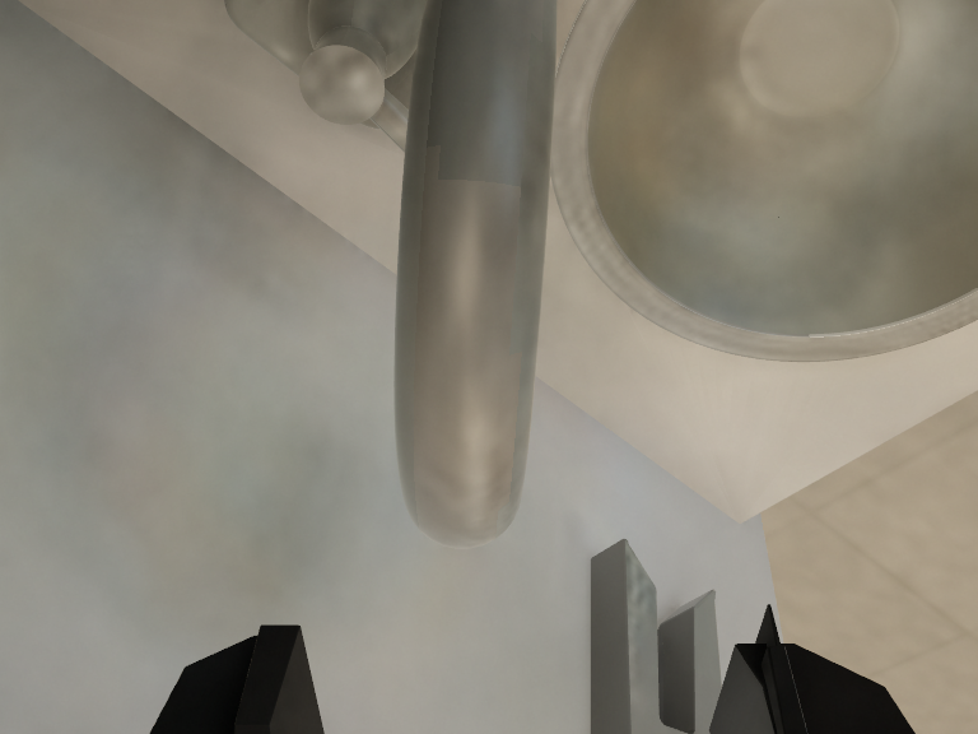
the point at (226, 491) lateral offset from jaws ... 6 centimetres left
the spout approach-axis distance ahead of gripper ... 4 centimetres
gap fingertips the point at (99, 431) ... 13 centimetres
